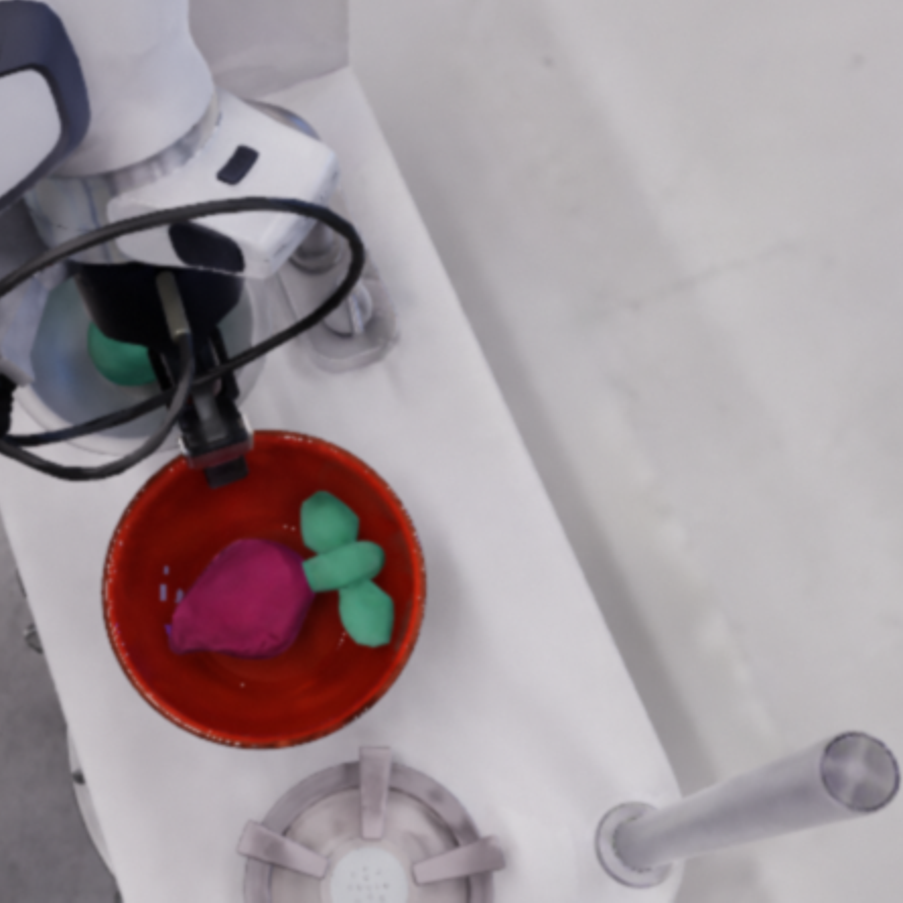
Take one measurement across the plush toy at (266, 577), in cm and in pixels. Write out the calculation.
Actual size ≈ 9.9 cm
Edge pixels: (189, 587), (385, 564)
Size in the image = √((385 - 189)² + (587 - 564)²) = 197 px
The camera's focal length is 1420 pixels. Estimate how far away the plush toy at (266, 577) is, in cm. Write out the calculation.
Distance from the camera = focal length × actual size / size in the image = 1420 × 9.9 / 197 = 71.4 cm
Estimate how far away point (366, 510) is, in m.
0.730
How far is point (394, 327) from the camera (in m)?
0.844
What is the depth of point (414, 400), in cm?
84.8
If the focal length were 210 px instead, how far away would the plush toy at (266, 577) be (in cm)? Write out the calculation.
Distance from the camera = focal length × actual size / size in the image = 210 × 9.9 / 197 = 10.6 cm
